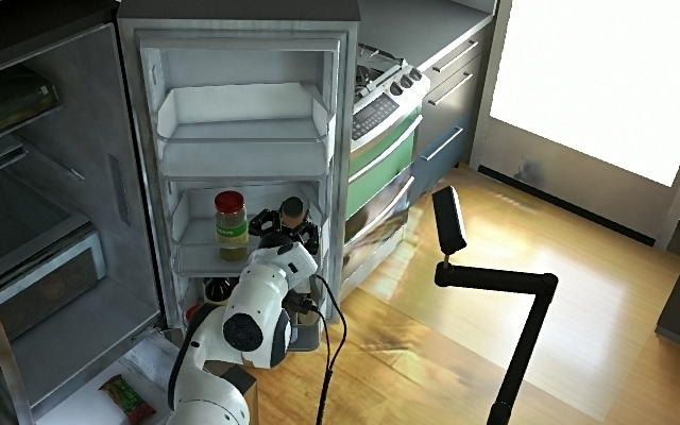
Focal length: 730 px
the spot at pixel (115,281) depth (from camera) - 2.01 m
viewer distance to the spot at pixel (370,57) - 3.01 m
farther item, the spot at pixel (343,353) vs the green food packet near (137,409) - the spot at pixel (343,353)
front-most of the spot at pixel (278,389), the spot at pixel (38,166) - the spot at pixel (38,166)
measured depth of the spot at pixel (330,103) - 1.45 m
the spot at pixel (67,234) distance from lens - 1.86 m
